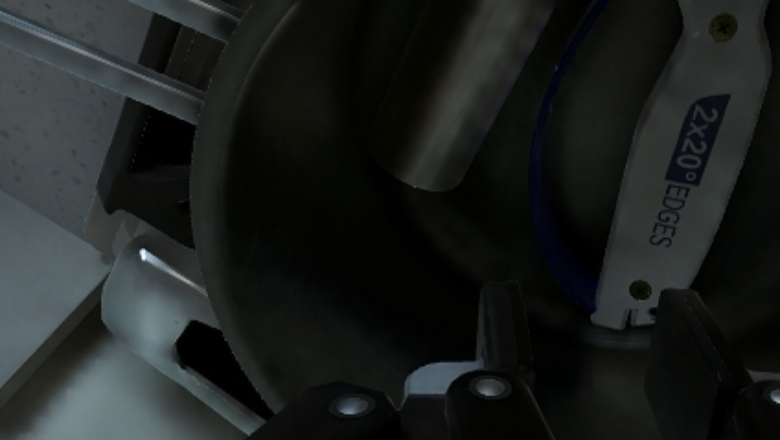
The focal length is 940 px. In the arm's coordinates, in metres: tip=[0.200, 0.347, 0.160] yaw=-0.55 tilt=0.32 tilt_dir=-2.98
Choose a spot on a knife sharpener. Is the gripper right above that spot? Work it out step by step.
Knife sharpener: at (672, 133)
Spot straight below the gripper: (636, 77)
Gap right in the image ≈ 0.012 m
Gap up in the image ≈ -0.008 m
Image right, in the arm's axes = (cos(yaw), sin(yaw)) = (cos(-0.55), sin(-0.55)) = (0.853, -0.523)
Image up, in the arm's axes = (-sin(yaw), cos(yaw)) = (0.523, 0.853)
Move = gap right * image right + gap up * image up = 0.012 * (0.853, -0.523) + (-0.008) * (0.523, 0.853) = (0.006, -0.013) m
New position = tip + move = (0.200, 0.347) + (0.006, -0.013) = (0.206, 0.334) m
Length of the move = sqrt(0.006^2 + (-0.013)^2) = 0.014 m
Lined up (within 0.02 m)? 0.014 < 0.02, so yes
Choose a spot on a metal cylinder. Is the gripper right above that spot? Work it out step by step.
Metal cylinder: at (433, 153)
Spot straight below the gripper: (636, 77)
Gap right in the image ≈ -0.052 m
Gap up in the image ≈ -0.017 m
Image right, in the arm's axes = (cos(yaw), sin(yaw)) = (cos(-0.55), sin(-0.55)) = (0.853, -0.523)
Image up, in the arm's axes = (-sin(yaw), cos(yaw)) = (0.523, 0.853)
Move = gap right * image right + gap up * image up = -0.052 * (0.853, -0.523) + (-0.017) * (0.523, 0.853) = (-0.053, 0.013) m
New position = tip + move = (0.200, 0.347) + (-0.053, 0.013) = (0.147, 0.360) m
Length of the move = sqrt((-0.053)^2 + 0.013^2) = 0.055 m
Lined up (within 0.02 m)? 0.055 >= 0.02, so no
